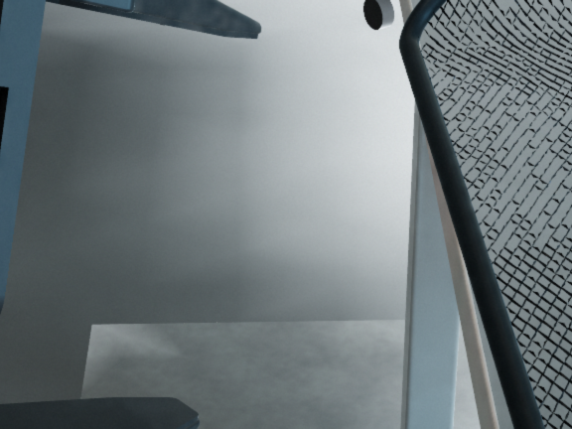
* **viewer distance to the spot at pixel column 100, row 170:** 2.23 m
* **the spot at pixel column 457, row 293 distance from lens:** 0.70 m
* **shallower of the spot at pixel column 300, row 218 and the spot at pixel column 454, row 214:** the spot at pixel column 454, row 214
* **lens-to-spot at pixel column 458, row 391 distance:** 1.80 m
* **the spot at pixel column 376, row 240 distance from lens:** 2.07 m
* **depth reading for the spot at pixel column 330, row 397:** 1.79 m
